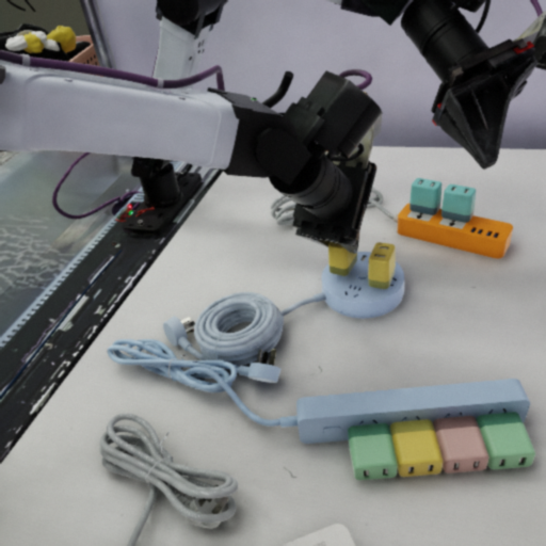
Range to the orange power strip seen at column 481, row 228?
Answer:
75.4 cm.
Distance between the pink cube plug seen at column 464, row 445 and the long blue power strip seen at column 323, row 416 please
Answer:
13.3 cm.
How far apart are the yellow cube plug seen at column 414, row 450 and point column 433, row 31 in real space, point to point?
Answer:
44.0 cm.
